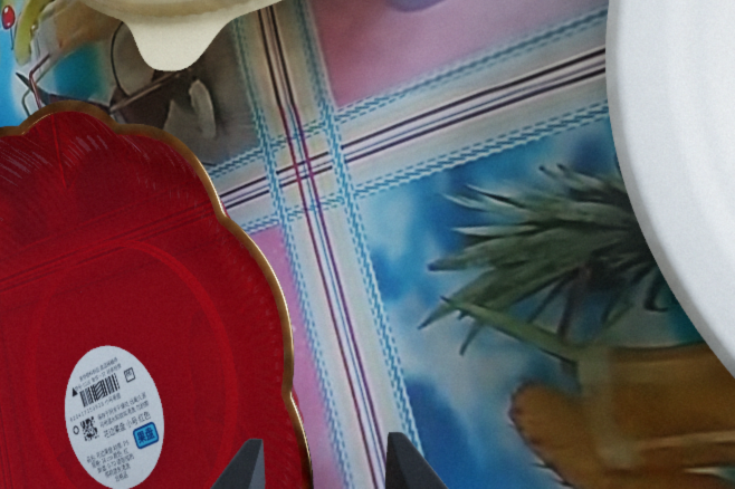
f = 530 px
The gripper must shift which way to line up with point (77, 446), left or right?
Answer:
Left, that's it.
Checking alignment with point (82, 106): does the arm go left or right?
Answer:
My answer: left.
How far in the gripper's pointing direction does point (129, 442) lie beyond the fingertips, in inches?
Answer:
1.8 inches or so.
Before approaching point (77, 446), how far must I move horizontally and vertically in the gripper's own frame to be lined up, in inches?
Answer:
You'd move 3.2 inches to the left and 2.0 inches down.
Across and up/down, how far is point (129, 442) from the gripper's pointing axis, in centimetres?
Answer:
To center point (129, 442) on the tool axis, the gripper moves 6.0 centimetres to the left and 4.1 centimetres down.
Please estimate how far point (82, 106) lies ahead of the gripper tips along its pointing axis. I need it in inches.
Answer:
I'd say 2.4 inches.
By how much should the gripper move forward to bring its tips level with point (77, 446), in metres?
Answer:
About 0.053 metres, forward only.
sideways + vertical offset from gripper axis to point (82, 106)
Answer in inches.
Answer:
Aligning the claw with point (82, 106) in the tool frame takes 2.6 inches to the left and 2.4 inches up.
